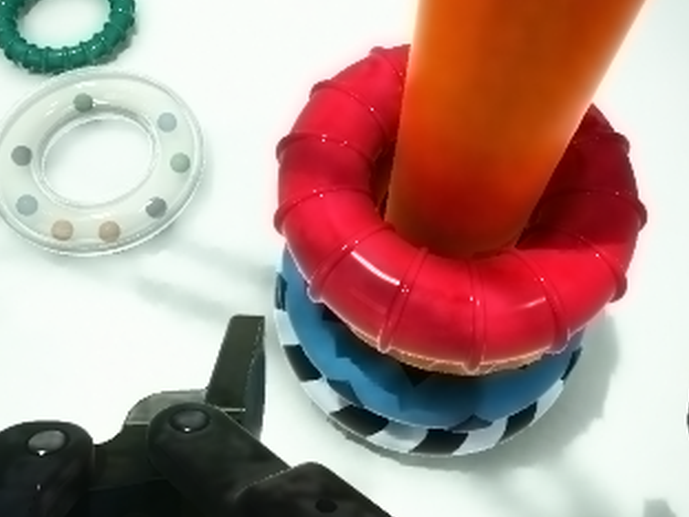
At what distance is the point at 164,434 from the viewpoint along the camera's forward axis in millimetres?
107

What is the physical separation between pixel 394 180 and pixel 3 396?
0.160 m

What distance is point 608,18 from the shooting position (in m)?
0.122

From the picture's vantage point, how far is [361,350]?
221mm

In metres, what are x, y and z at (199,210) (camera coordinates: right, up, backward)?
(-0.057, 0.019, -0.298)

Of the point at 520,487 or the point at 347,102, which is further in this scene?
the point at 520,487

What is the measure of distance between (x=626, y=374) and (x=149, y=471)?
21.1 cm

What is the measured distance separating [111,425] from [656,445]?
18.2cm

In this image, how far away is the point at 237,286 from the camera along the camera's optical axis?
0.285 meters

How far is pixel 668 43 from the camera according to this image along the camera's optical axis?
0.347 metres

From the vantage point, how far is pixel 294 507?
8.8 cm

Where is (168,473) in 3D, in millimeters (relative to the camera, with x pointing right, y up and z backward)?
(-23, -28, -105)

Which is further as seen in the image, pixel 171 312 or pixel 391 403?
pixel 171 312

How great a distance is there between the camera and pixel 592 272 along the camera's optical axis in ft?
0.596

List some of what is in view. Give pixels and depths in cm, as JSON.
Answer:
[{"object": "clear ring", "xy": [129, 98], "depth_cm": 29.5}, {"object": "green ring", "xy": [3, 16], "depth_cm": 32.2}, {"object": "ribbed ring", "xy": [590, 222], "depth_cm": 18.6}]

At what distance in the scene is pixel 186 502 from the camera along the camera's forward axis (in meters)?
0.109

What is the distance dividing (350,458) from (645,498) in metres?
0.095
